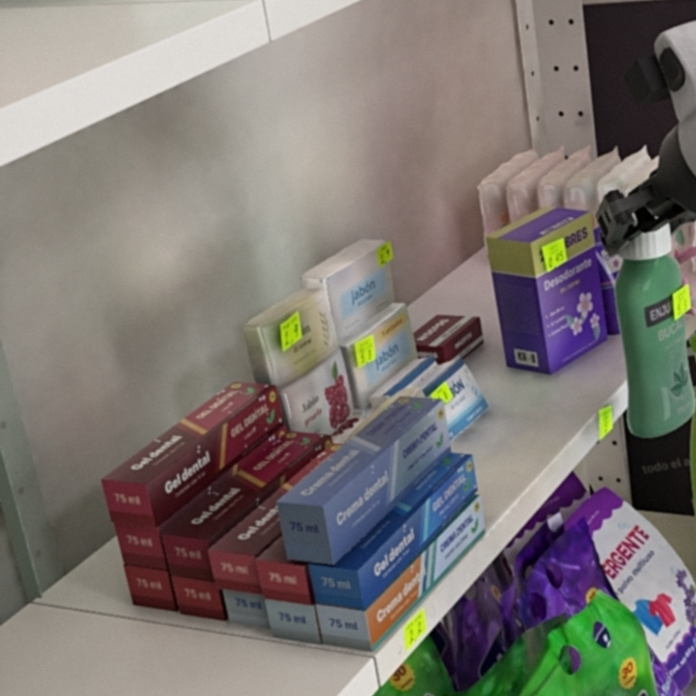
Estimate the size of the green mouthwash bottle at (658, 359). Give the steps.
Actual size ~ 14.4 cm
Edge pixels: (648, 259), (666, 433)
Apparent size = sqrt((666 - 648)**2 + (433 - 259)**2) = 175 px
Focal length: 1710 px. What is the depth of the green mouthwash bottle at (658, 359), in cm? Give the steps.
Distance = focal length * actual size / apparent size = 1710 * 14.4 / 175 = 140.7 cm
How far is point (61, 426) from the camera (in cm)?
128.5
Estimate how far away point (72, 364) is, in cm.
129.0
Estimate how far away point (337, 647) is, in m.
1.14
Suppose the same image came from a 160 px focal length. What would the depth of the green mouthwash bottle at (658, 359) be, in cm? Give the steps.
Distance = focal length * actual size / apparent size = 160 * 14.4 / 175 = 13.2 cm
